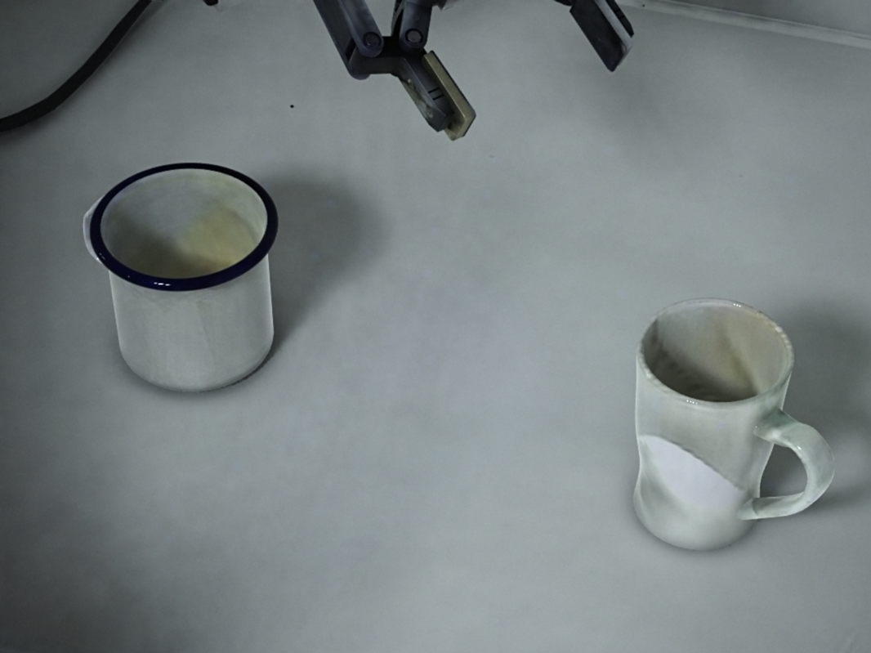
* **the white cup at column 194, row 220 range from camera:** 111cm
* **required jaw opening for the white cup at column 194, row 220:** 9cm
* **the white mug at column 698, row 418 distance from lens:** 96cm
